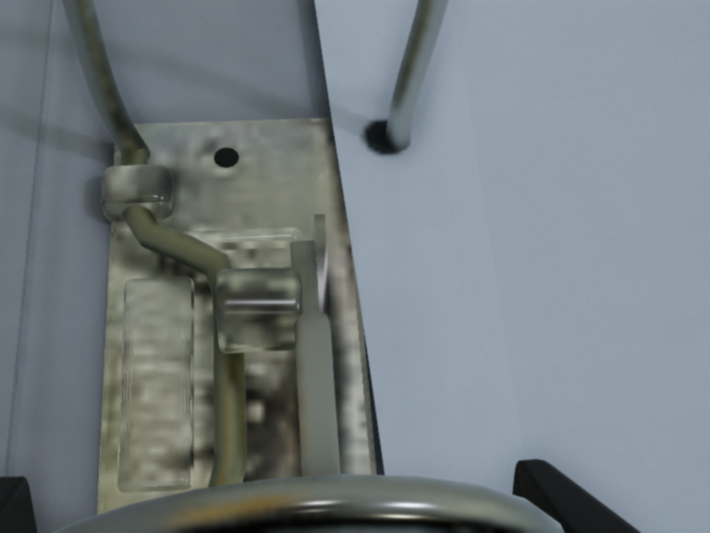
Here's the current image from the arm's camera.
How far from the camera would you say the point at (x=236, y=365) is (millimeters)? around 144 millimetres
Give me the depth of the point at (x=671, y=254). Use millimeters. around 162 millimetres
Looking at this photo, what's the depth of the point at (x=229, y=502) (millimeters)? around 71 millimetres
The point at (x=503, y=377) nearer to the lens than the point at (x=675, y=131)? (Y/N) Y
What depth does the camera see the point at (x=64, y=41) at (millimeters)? around 181 millimetres
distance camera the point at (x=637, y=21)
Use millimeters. around 186 millimetres
